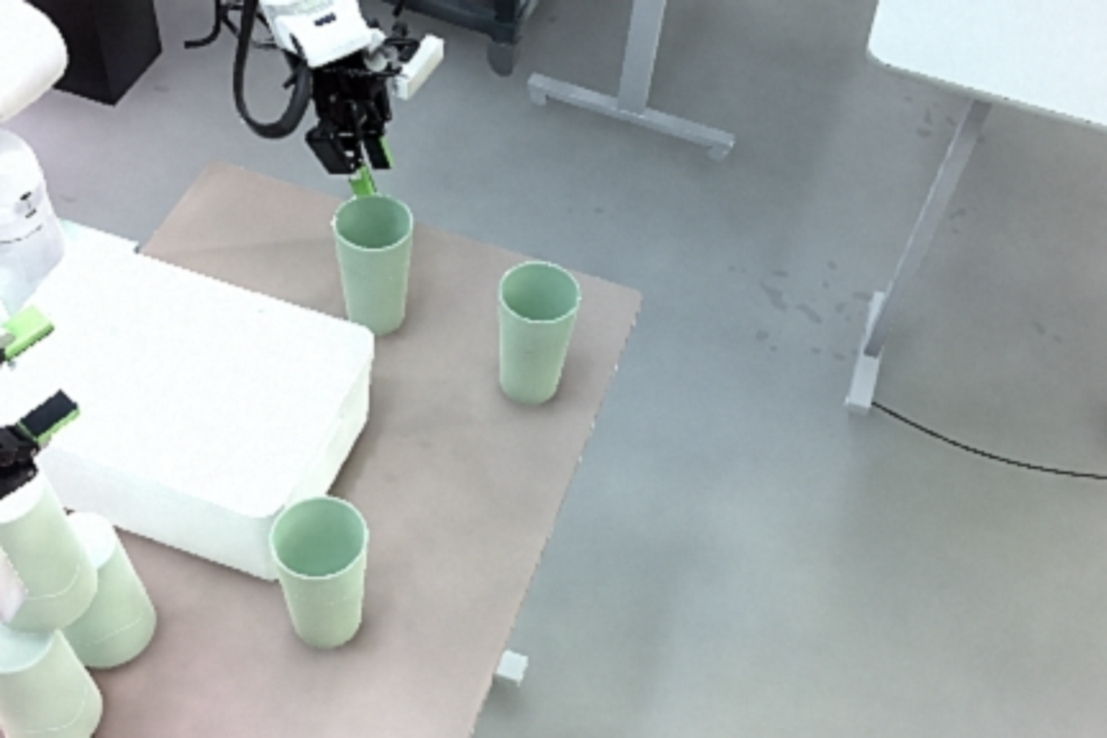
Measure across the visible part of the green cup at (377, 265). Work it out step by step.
Physical size ~ 7.5 cm
Endpoints: (341, 265), (409, 265)
Size in the image = 409 - 341 = 68 px
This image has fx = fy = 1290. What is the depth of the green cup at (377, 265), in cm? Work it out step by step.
Distance = focal length * physical size / size in the image = 1290 * 7.5 / 68 = 142.3 cm
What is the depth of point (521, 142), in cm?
310.1
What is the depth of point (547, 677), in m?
2.252
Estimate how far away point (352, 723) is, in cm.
123.1
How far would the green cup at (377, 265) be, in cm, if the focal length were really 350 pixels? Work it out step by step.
Distance = focal length * physical size / size in the image = 350 * 7.5 / 68 = 38.6 cm
